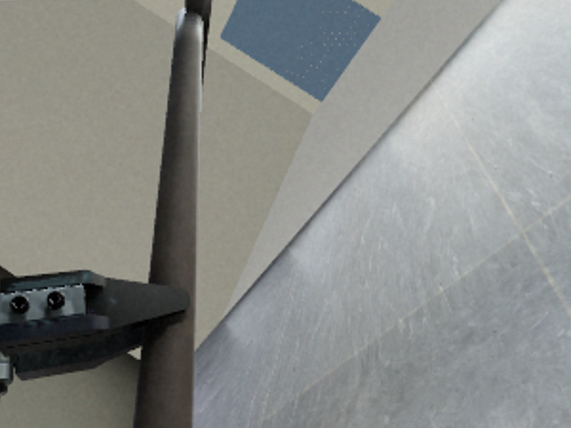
**Compute the depth of the spot at (193, 322) in camera coordinates. (Unit: inches) Tell me briefly.**
The camera depth at the spot at (193, 322) is 5.2 inches.

**Tell me the distance from the viewpoint to the spot at (170, 158). (Unit: inches) Tell me briefly.**
The spot at (170, 158) is at a depth of 6.7 inches.

**depth from camera for the spot at (181, 240)
(Unit: inches) Answer in a sentence.**
Seen from the camera, the spot at (181, 240) lies at a depth of 5.8 inches.

**Along the viewing direction, how far away is the spot at (149, 423)? (Unit: inches) Answer in a sentence.**
The distance between the lens and the spot at (149, 423) is 4.2 inches.

